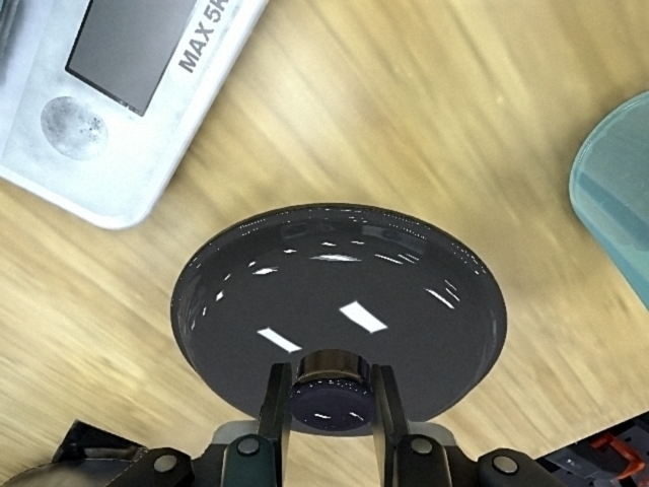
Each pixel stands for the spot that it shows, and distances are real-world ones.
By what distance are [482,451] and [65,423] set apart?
0.22 metres

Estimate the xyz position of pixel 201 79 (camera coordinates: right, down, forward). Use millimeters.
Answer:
(-34, -45, 121)

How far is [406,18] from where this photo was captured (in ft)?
0.42

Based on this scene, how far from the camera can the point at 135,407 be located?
0.21 meters

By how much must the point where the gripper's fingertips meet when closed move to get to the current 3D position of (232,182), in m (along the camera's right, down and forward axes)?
(-0.035, -0.072, 0.003)

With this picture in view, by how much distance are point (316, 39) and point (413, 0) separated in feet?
0.10

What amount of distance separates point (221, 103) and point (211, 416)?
15.3 centimetres

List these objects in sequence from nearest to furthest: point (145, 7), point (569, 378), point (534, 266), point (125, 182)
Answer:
point (145, 7) → point (125, 182) → point (534, 266) → point (569, 378)

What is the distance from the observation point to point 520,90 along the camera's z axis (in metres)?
0.14

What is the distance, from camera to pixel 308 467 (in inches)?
9.45

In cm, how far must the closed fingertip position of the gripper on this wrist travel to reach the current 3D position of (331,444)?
9.6

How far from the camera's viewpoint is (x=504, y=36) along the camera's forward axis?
13.2cm

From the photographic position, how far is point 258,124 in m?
0.14

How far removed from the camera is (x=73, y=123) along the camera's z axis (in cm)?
12.7

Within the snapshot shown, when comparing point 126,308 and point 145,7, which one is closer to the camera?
point 145,7

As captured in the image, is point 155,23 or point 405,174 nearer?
point 155,23

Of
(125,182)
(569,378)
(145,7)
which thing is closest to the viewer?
(145,7)

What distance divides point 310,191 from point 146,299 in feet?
0.27

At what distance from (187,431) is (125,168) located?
0.15 meters

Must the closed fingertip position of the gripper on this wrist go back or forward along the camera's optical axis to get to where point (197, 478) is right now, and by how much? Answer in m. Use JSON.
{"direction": "back", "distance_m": 0.050}

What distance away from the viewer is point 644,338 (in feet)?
0.64

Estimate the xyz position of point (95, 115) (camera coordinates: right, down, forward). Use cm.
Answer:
(-6.6, -3.7, 12.6)

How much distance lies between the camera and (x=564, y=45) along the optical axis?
0.13m

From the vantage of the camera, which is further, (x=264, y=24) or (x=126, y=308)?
(x=126, y=308)

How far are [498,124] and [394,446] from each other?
105 millimetres

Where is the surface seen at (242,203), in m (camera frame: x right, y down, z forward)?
(-0.030, -0.015, 0.159)

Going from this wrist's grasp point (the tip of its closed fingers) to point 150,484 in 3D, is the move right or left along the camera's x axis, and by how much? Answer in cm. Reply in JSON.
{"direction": "left", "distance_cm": 4.0}
